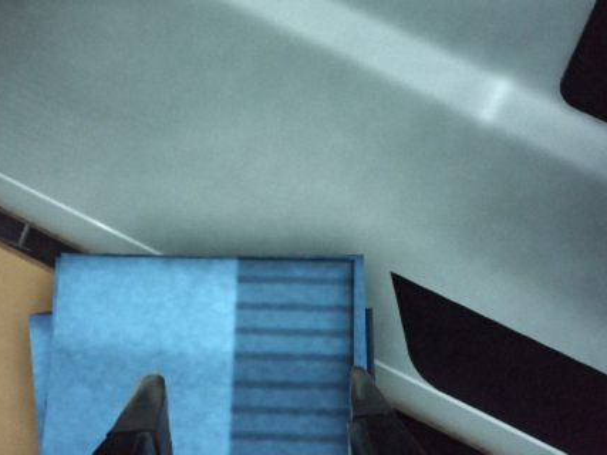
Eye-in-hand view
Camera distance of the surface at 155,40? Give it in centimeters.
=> The depth is 23.1 cm.
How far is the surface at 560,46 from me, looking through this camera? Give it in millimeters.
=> Around 229 mm.
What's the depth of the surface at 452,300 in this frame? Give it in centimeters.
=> The depth is 21.5 cm.
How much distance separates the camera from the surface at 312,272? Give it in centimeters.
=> 19.0 cm.
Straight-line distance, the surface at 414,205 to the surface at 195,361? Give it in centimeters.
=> approx 8.6 cm
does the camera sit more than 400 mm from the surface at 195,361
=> No
